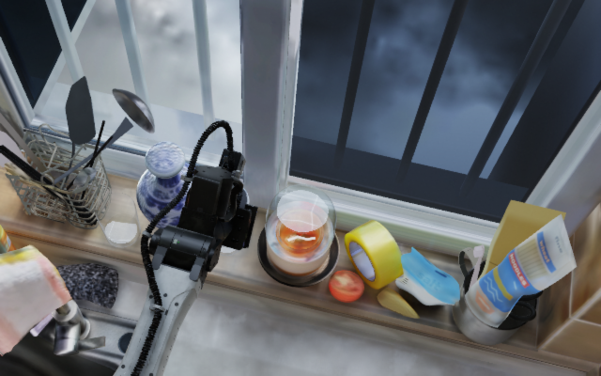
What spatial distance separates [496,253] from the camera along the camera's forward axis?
1.267 meters

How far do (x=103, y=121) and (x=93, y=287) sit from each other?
34.6 centimetres

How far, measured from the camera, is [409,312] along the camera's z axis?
1350 mm

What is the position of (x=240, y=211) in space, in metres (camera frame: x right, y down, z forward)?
(-0.091, 0.036, 1.160)

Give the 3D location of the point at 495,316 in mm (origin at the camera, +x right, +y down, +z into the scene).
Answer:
(319, 210, 1246)

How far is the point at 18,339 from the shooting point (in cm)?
115.3

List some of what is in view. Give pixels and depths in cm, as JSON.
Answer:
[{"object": "yellow tape roll", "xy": [373, 244], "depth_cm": 129.6}, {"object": "wire utensil rack", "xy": [85, 174], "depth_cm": 128.1}, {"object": "clear drinking glass", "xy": [125, 229], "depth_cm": 132.7}]

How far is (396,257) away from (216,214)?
0.380 meters

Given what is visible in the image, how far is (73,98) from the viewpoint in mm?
1176

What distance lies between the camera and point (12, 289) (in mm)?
1106

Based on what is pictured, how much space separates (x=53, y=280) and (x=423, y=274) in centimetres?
59.1

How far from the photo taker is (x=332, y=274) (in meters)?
1.364

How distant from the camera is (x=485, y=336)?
1.297 metres

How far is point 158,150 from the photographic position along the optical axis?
1239 mm

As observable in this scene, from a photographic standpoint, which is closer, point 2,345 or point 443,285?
point 2,345

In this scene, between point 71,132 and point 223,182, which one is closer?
point 223,182

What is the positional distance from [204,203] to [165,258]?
3.67 inches

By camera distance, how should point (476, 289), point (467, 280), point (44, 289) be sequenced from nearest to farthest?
point (44, 289), point (476, 289), point (467, 280)
